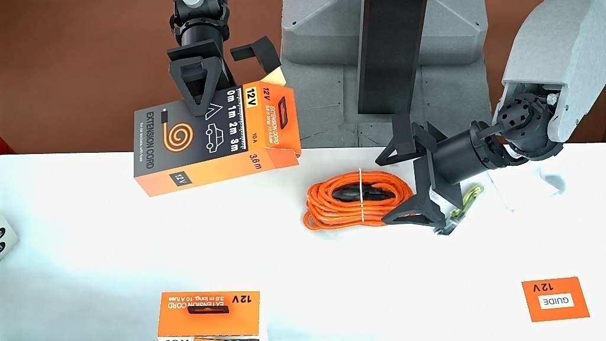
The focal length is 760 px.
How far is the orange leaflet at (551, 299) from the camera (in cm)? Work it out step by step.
Physical size ~ 7.4 cm
Edges: (526, 302), (583, 296)
Size in the image = sqrt((583 - 526)**2 + (302 - 296)**2) = 57 px
Distance from the camera = focal length * physical size / size in the image = 760 * 7.4 / 57 = 98.7 cm
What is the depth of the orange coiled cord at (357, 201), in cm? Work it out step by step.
Physical size ~ 7.3 cm
Edges: (356, 171), (359, 224)
Size in the image = sqrt((359 - 356)**2 + (224 - 171)**2) = 53 px
Distance from the camera = focal length * physical size / size in the image = 760 * 7.3 / 53 = 104.7 cm
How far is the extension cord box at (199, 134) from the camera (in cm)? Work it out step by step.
Physical size ~ 21.0 cm
Edges: (133, 149), (296, 114)
Size in the image = sqrt((296 - 133)**2 + (149 - 114)**2) = 167 px
Distance from the camera = focal length * physical size / size in the image = 760 * 21.0 / 167 = 95.6 cm
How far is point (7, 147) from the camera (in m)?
1.90
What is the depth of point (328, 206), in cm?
101.6
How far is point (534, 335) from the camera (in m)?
0.95
